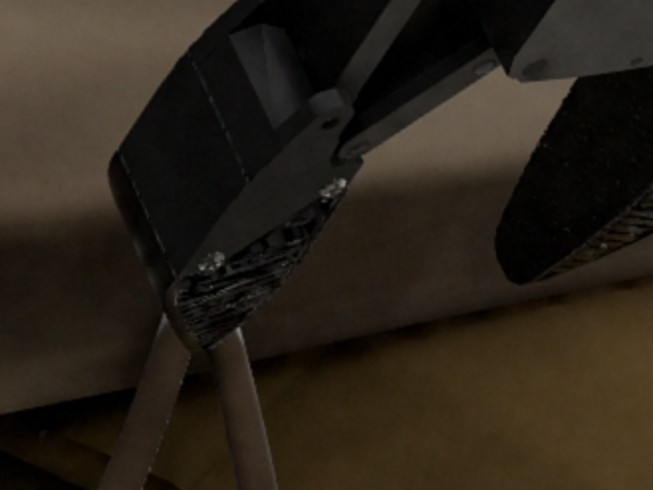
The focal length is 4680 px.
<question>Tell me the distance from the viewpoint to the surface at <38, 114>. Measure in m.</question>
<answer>0.863 metres</answer>
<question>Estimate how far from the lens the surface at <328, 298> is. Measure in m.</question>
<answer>0.885 metres</answer>
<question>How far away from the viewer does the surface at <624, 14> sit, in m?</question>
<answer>0.733 metres</answer>
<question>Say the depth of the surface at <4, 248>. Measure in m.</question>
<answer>0.831 metres</answer>
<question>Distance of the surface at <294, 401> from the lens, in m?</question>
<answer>0.885 metres</answer>
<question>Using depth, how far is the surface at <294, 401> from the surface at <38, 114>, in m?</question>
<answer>0.075 metres</answer>
